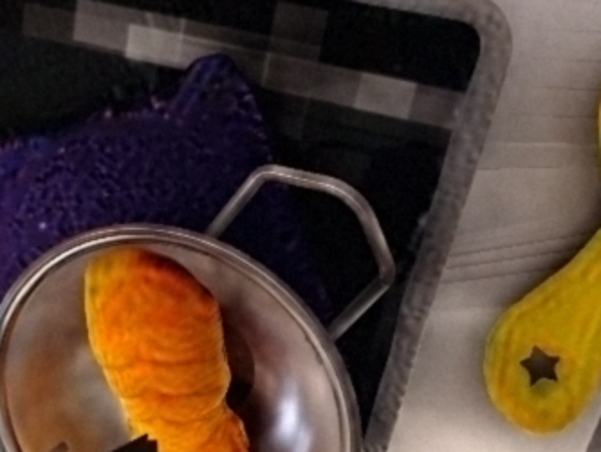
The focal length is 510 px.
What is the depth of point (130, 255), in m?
0.110
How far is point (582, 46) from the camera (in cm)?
12.0
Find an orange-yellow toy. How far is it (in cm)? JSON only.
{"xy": [139, 337], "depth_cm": 10.8}
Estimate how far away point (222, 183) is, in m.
0.135
